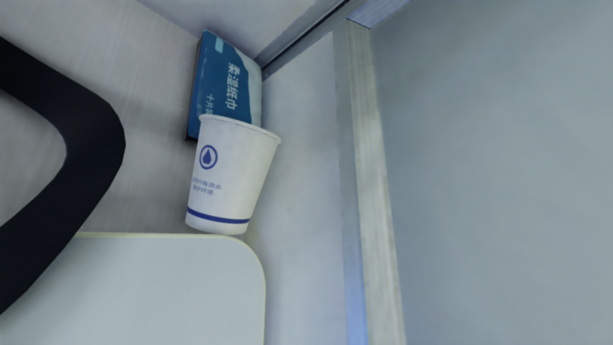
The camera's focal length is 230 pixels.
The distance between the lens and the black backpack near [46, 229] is 9.3 centimetres.
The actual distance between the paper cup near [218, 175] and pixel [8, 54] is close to 15.0 centimetres.
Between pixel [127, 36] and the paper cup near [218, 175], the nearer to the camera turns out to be the paper cup near [218, 175].
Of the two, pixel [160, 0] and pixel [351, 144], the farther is pixel [160, 0].
